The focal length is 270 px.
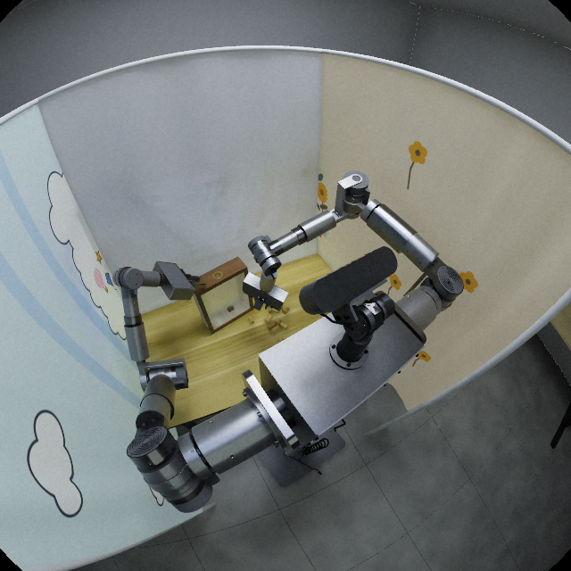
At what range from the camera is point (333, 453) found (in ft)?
4.552

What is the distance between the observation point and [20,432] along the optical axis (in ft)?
0.755

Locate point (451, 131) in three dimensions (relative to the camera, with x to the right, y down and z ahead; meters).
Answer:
(0.394, -0.364, 0.474)

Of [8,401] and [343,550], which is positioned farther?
[343,550]

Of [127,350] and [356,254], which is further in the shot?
[356,254]

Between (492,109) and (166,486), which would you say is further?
(492,109)

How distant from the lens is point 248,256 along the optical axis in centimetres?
125.1

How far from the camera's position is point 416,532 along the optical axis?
103.1cm

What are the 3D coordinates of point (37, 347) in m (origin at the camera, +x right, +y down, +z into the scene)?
(-0.504, 0.126, 0.366)

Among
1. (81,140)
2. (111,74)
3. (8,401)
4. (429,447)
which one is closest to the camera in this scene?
(8,401)

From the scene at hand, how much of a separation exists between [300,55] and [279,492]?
6.831 ft

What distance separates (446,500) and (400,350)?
1.722 meters

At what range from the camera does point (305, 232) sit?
75.3cm

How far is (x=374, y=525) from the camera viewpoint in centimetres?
110.0

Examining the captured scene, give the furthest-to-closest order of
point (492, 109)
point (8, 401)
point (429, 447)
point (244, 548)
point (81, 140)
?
point (429, 447) > point (244, 548) > point (81, 140) > point (492, 109) > point (8, 401)

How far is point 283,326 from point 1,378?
1.005 meters

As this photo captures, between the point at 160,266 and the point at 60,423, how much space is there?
566 mm

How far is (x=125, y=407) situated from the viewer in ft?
2.252

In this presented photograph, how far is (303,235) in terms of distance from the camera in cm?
75.5

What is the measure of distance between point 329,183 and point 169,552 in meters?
2.211

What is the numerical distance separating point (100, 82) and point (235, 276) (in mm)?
825

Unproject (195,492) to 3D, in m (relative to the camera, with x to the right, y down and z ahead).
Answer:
(-0.160, 0.368, 0.359)

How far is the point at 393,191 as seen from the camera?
0.754 meters
